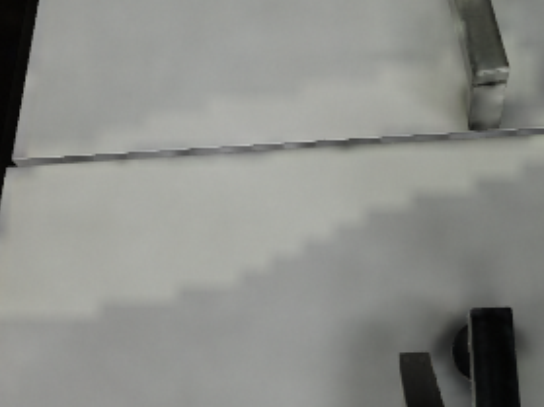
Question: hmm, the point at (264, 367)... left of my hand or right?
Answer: left

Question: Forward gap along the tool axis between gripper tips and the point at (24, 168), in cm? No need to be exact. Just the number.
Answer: 11

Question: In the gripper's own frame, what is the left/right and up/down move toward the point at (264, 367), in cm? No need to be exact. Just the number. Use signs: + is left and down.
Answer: [+7, +2]

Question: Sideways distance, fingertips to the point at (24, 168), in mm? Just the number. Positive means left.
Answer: +160

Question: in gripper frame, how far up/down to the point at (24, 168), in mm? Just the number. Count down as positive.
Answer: -36

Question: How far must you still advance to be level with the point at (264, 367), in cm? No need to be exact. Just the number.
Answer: 6

